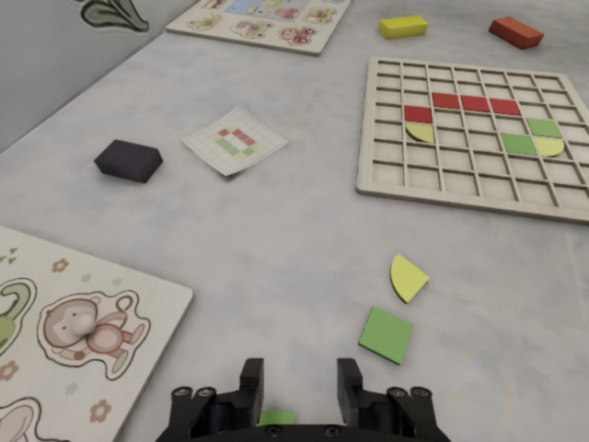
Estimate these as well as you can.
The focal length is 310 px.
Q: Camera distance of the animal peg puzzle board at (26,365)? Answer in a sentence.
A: From where the picture was taken, the animal peg puzzle board at (26,365) is about 0.173 metres away.
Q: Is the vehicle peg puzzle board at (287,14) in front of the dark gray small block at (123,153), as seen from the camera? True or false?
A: false
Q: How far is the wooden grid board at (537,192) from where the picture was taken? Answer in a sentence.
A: From where the picture was taken, the wooden grid board at (537,192) is about 0.253 metres away.
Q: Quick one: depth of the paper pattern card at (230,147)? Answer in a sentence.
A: From the lens, the paper pattern card at (230,147) is about 0.289 metres away.
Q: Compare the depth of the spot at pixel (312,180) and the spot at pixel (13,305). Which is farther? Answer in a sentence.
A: Seen from the camera, of the spot at pixel (312,180) and the spot at pixel (13,305) the further one is the spot at pixel (312,180).
